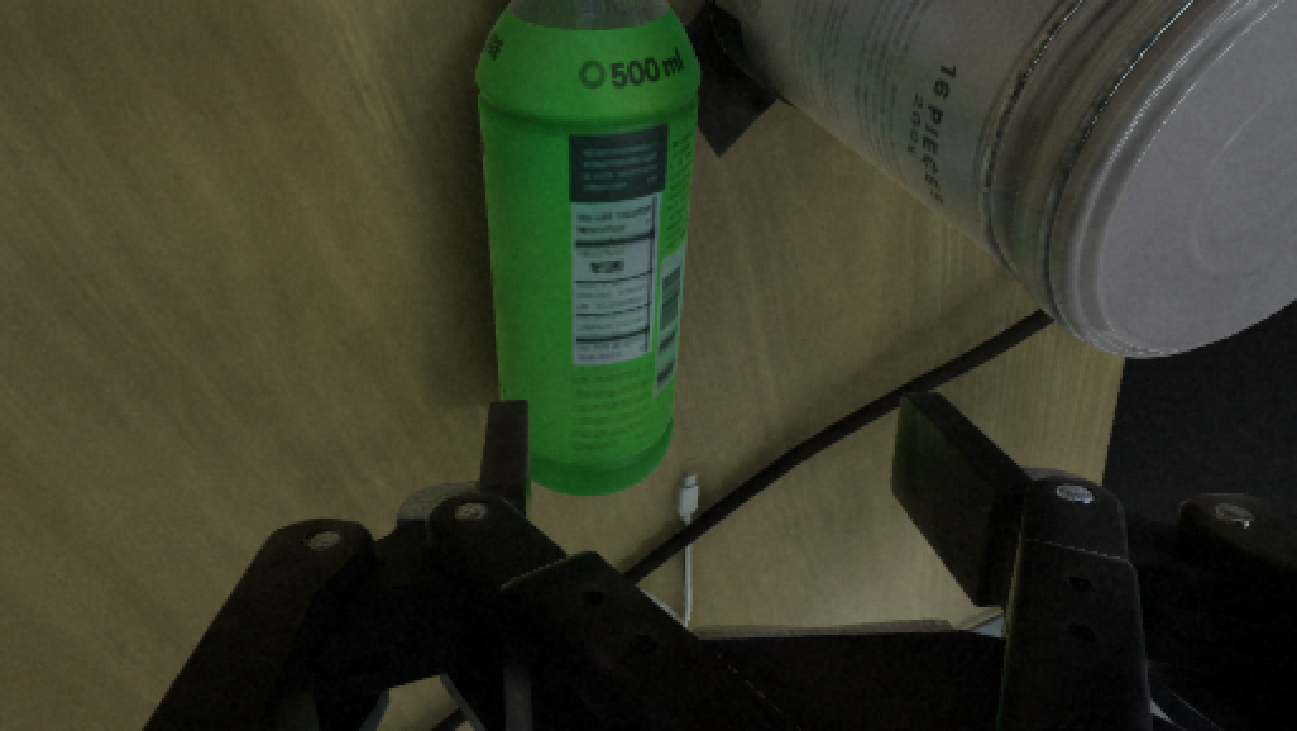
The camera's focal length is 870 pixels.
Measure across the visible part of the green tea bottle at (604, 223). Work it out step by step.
Real span ≈ 6.2 cm
Edge pixels: (488, 223), (687, 223)
Span in pixels = 687 - 488 = 199 px
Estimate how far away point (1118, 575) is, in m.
0.10
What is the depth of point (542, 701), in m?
0.10
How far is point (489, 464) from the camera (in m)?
0.14
